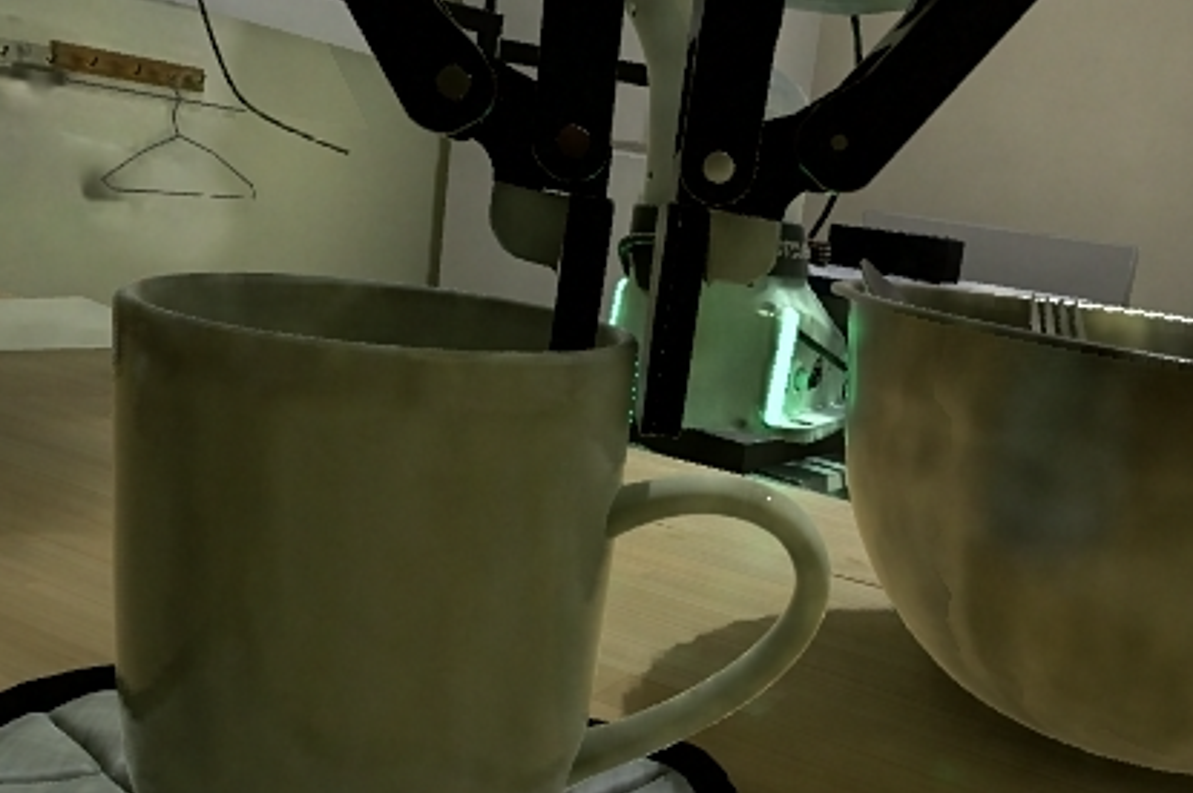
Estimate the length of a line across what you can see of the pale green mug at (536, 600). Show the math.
Physical span ≈ 11.0 cm
Endpoints: (112, 600), (827, 600)
Span in the image = 827 - 112 = 715 px
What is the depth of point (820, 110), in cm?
17.9
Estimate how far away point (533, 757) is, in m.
0.184
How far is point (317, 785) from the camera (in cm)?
16.7
